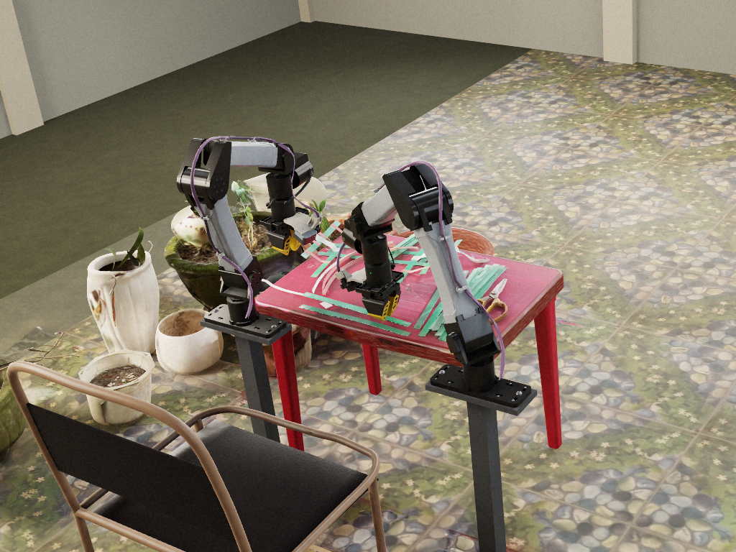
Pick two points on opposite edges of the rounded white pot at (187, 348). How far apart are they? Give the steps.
Physical size: about 20.0 cm
Edge pixels: (155, 348), (222, 334)
Size in pixels = sqrt((222 - 155)^2 + (348 - 334)^2) = 68 px
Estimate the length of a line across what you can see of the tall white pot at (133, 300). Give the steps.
Physical size: about 21.5 cm
Edge pixels: (89, 305), (158, 286)
Size in pixels = sqrt((158 - 89)^2 + (305 - 286)^2) = 72 px
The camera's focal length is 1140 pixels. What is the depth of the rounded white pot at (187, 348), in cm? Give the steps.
Distance from the camera = focal length * physical size / size in pixels = 1140 * 20.0 / 68 = 335.3 cm
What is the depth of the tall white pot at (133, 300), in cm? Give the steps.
Distance from the camera = focal length * physical size / size in pixels = 1140 * 21.5 / 72 = 340.4 cm
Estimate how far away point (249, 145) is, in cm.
248.2
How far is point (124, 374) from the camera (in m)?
3.255
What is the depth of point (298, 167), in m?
2.657
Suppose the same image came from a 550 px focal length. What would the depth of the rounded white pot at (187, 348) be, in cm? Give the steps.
Distance from the camera = focal length * physical size / size in pixels = 550 * 20.0 / 68 = 161.8 cm
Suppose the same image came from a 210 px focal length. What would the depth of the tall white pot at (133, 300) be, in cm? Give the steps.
Distance from the camera = focal length * physical size / size in pixels = 210 * 21.5 / 72 = 62.7 cm
